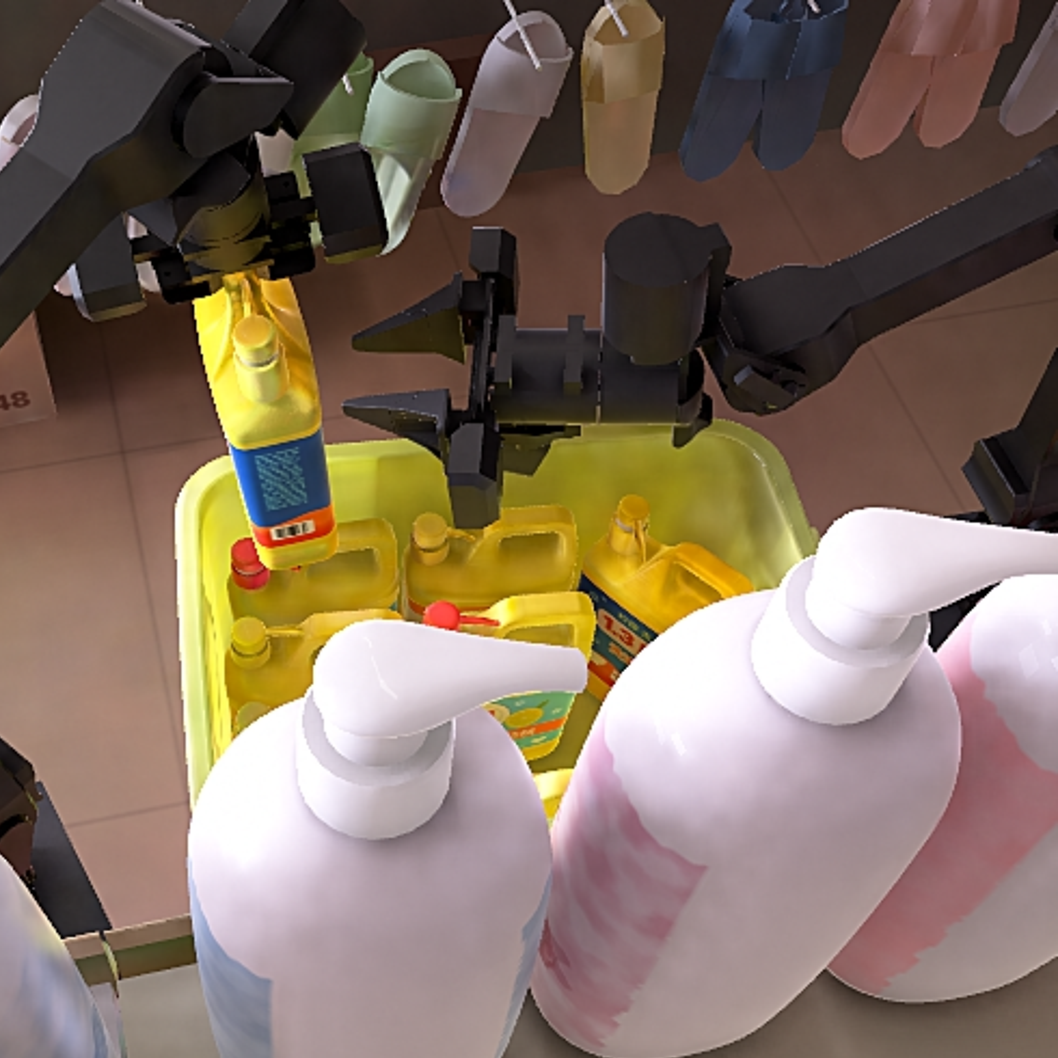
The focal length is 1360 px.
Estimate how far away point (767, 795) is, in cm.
31.1
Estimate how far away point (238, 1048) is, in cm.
37.0
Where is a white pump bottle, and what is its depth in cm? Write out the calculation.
Location: (299, 996)
Edges: (192, 921), (543, 921)
Apparent span = 543 - 192 = 351 px
Actual span ≈ 8.4 cm
Distance from the camera = focal length × actual span / apparent span = 1360 × 8.4 / 351 = 32.5 cm
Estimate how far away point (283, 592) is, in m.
1.14
